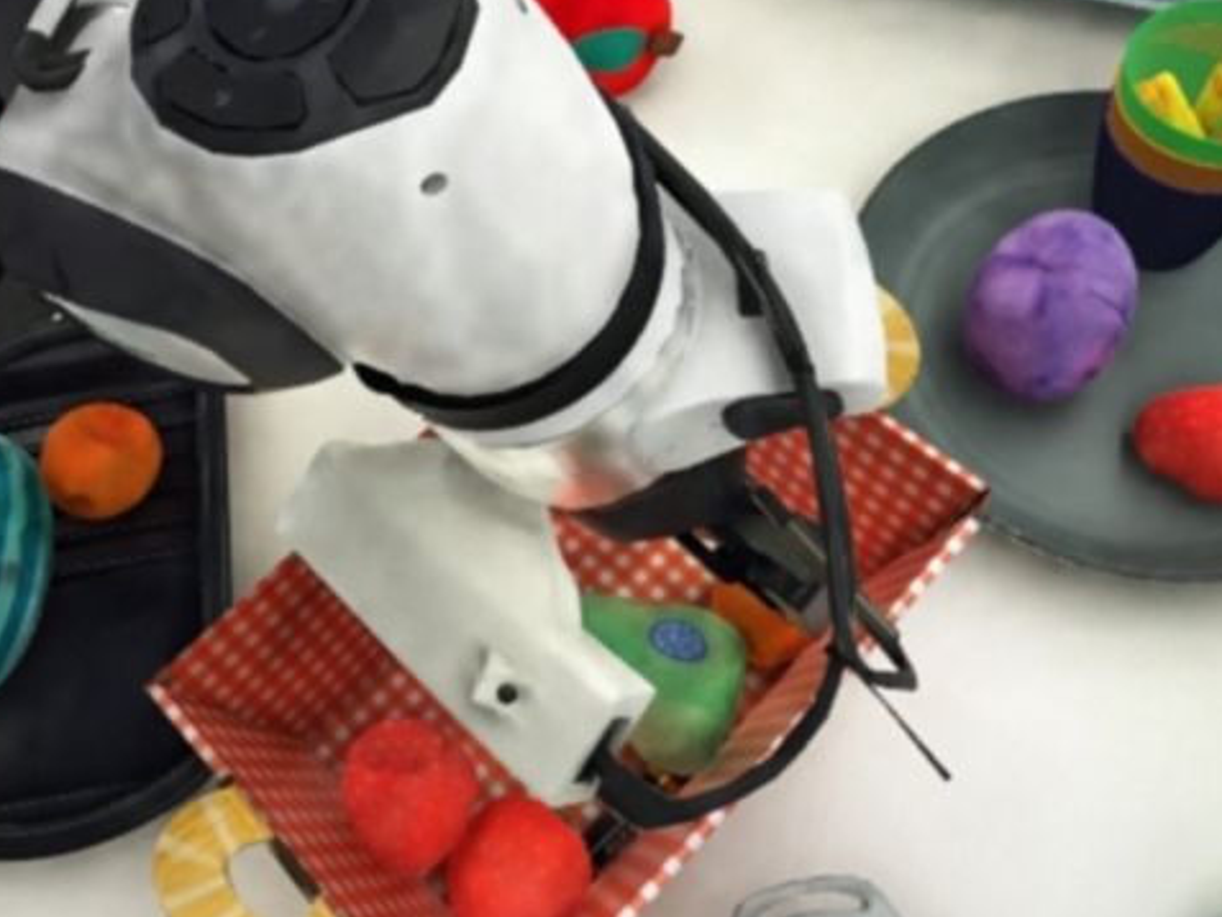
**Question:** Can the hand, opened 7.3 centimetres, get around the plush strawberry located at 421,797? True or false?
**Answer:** True

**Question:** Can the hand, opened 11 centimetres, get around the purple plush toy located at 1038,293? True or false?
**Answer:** True

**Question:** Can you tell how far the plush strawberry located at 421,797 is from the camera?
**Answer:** 46.7 centimetres

